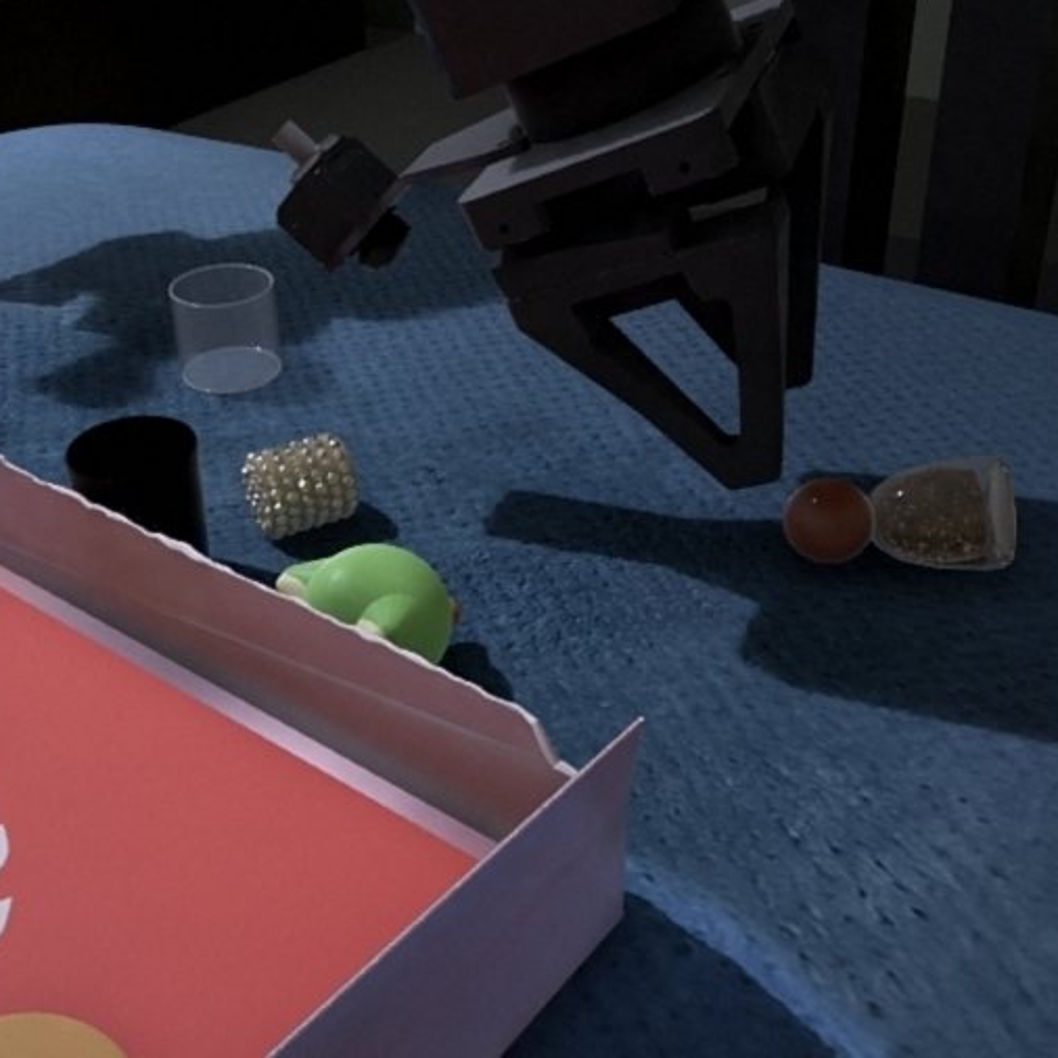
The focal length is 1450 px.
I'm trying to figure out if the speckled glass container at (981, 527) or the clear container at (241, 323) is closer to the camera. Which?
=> the speckled glass container
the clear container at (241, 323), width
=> 3.6 centimetres
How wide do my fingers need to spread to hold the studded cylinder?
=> 2.4 centimetres
